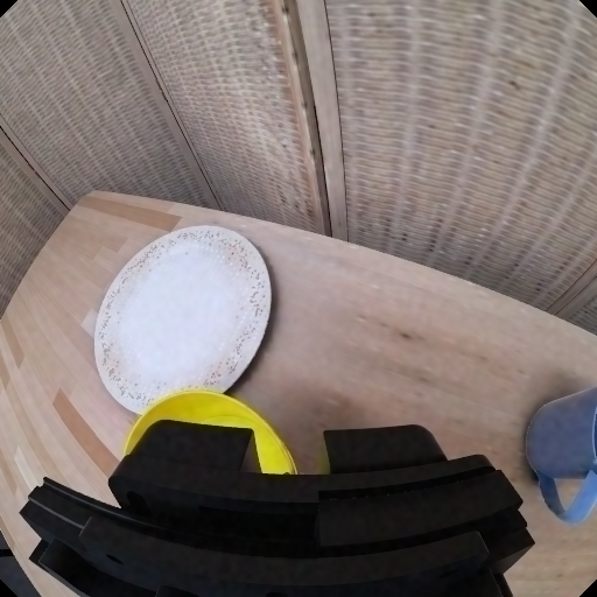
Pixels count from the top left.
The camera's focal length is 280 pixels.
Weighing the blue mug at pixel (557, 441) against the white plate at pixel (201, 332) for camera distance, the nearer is the blue mug.
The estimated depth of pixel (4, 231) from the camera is 400 millimetres.
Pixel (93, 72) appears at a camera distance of 319 millimetres.
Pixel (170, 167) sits 578 millimetres from the camera.
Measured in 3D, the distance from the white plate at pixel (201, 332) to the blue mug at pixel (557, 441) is 364 millimetres.
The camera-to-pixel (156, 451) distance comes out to 36 millimetres.
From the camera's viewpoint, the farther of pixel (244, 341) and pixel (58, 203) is pixel (58, 203).
